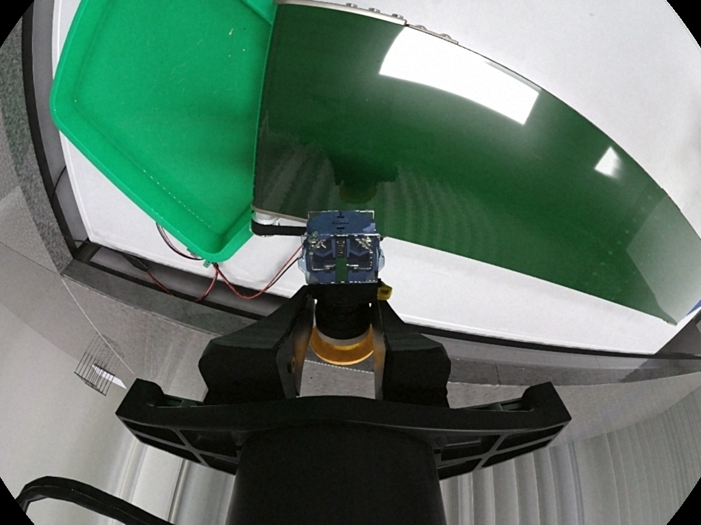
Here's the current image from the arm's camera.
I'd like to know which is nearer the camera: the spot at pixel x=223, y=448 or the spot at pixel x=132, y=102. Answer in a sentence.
Between the spot at pixel x=223, y=448 and the spot at pixel x=132, y=102, the one more in the foreground is the spot at pixel x=223, y=448.
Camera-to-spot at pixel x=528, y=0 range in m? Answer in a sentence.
The estimated depth of the spot at pixel x=528, y=0 from the camera is 0.123 m.
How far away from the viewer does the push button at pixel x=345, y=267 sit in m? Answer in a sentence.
The range from the camera to the push button at pixel x=345, y=267 is 0.115 m.
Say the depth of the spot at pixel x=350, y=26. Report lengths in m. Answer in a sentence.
The range from the camera to the spot at pixel x=350, y=26 is 0.116 m.
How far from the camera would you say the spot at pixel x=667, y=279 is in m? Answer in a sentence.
The depth of the spot at pixel x=667, y=279 is 0.210 m.
